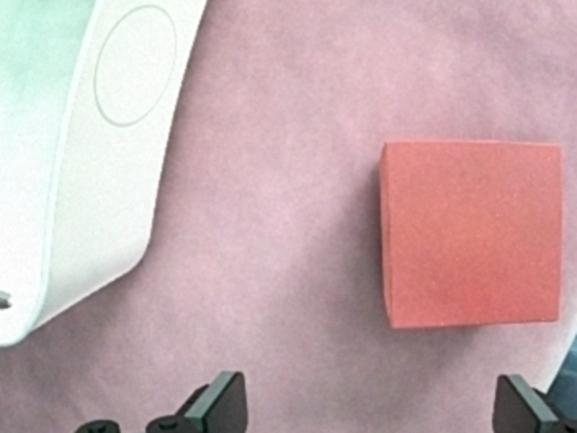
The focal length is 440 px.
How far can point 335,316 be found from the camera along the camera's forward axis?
23.2cm

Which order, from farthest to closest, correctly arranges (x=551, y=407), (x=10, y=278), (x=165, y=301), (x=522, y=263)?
1. (x=165, y=301)
2. (x=10, y=278)
3. (x=522, y=263)
4. (x=551, y=407)

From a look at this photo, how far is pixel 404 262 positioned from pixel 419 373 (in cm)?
9.9

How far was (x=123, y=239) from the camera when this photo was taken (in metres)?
0.203

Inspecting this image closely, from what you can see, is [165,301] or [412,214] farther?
[165,301]

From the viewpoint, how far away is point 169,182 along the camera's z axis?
0.247 metres

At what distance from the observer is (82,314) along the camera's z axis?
26.1 centimetres

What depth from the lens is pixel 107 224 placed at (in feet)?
0.600

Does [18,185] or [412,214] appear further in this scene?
[18,185]

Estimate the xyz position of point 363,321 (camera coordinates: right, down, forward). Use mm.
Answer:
(41, 57, 229)

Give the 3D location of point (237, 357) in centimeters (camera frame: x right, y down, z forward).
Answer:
(-3.1, 8.0, 24.3)

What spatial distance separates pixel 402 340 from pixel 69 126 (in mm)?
192

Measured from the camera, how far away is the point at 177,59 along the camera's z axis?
0.716 feet

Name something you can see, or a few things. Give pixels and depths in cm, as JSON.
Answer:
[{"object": "white basket", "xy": [7, 105], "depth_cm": 26.3}, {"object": "red block", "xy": [479, 255], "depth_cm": 15.5}]

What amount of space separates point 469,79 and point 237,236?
6.00 inches

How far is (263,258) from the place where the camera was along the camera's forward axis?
23.8cm

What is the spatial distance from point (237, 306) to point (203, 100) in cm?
11.8

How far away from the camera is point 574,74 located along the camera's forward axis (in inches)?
8.09
